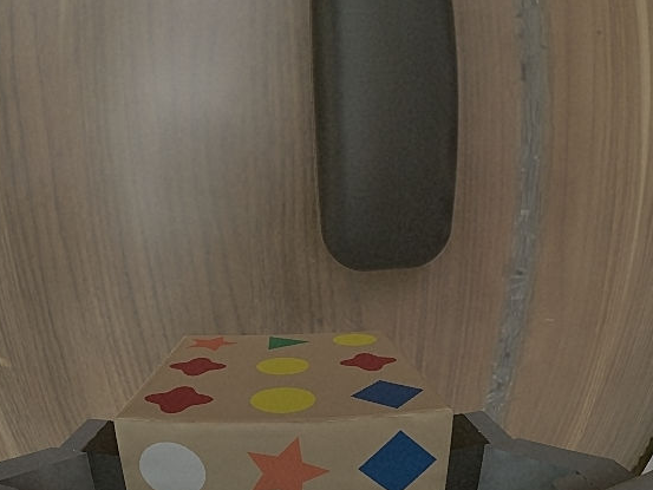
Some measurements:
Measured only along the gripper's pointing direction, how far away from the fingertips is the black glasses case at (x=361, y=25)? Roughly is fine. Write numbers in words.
Seven centimetres.
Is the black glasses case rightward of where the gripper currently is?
Yes.
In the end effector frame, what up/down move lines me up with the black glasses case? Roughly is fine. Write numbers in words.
Up thirteen centimetres.
